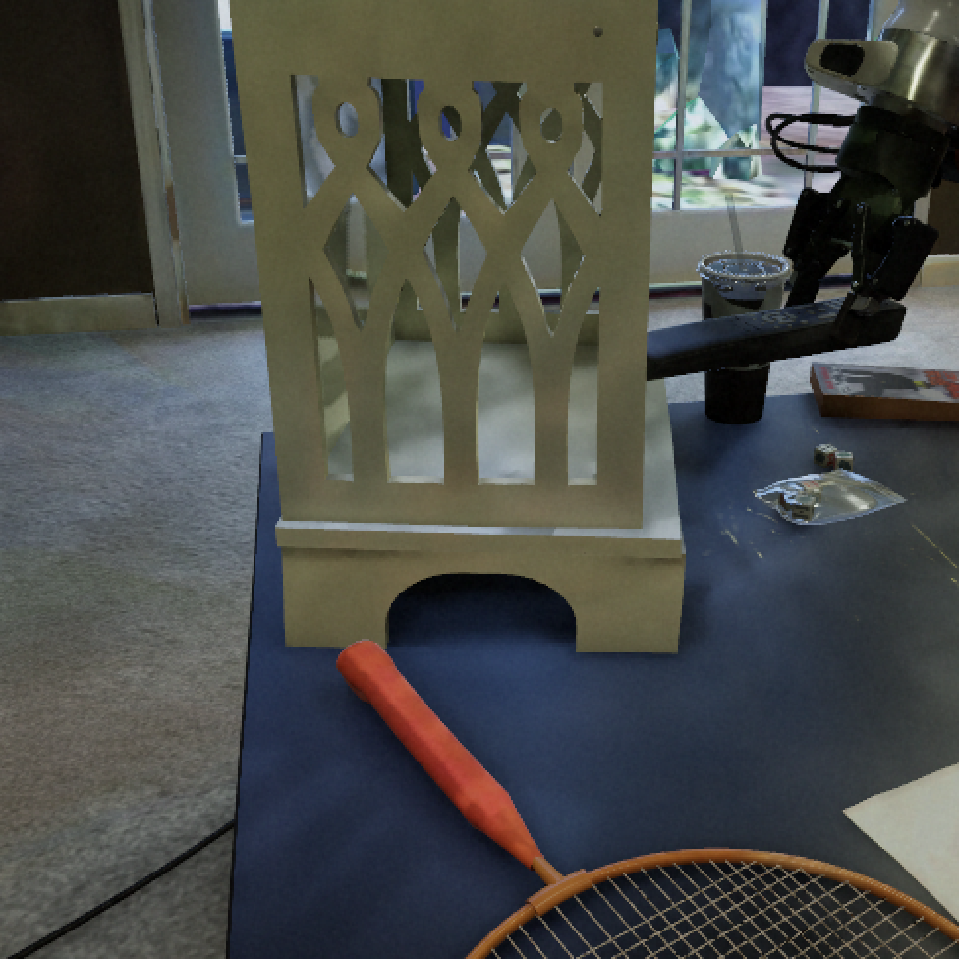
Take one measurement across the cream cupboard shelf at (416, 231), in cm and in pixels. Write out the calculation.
Real size: about 23.3 cm
Opposite edges: (255, 236), (650, 224)
Size in pixels = sqrt((650 - 255)^2 + (236 - 224)^2) = 395 px
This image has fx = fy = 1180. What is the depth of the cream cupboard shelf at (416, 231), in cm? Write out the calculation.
Depth = focal length * real size / size in pixels = 1180 * 23.3 / 395 = 69.6 cm
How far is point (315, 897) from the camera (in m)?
0.59
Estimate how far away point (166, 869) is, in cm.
112.9
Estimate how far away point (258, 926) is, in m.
0.57
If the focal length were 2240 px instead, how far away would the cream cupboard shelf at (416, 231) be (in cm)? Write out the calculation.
Depth = focal length * real size / size in pixels = 2240 * 23.3 / 395 = 132.1 cm
